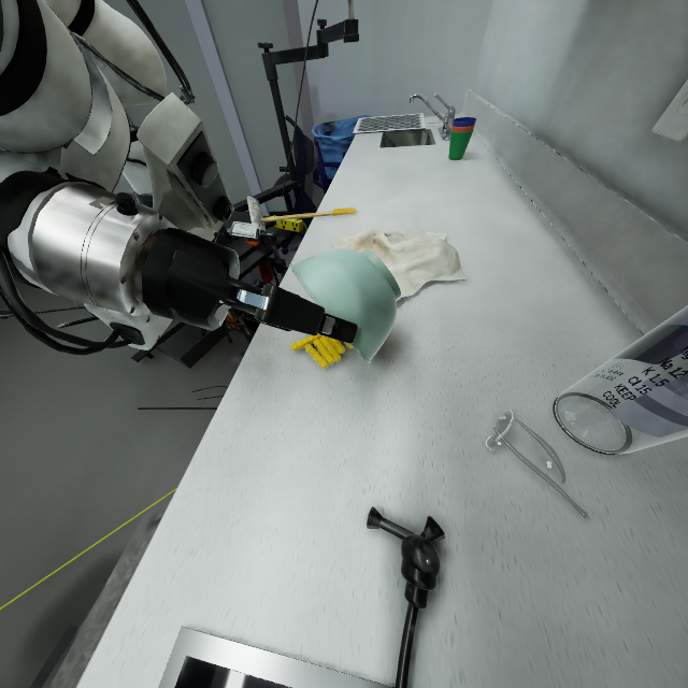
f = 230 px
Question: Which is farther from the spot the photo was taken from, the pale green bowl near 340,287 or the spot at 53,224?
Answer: the pale green bowl near 340,287

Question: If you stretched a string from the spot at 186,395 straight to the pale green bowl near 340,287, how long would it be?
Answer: ~147.6 cm

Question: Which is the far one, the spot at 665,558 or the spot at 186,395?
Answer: the spot at 186,395

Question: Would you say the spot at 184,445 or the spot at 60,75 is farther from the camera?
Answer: the spot at 184,445

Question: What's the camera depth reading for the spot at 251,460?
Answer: ~28.0 cm

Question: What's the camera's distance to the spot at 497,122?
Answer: ~92.2 cm

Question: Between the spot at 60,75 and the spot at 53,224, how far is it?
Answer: ~8.3 cm

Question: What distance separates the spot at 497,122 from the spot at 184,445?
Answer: ~200.2 cm

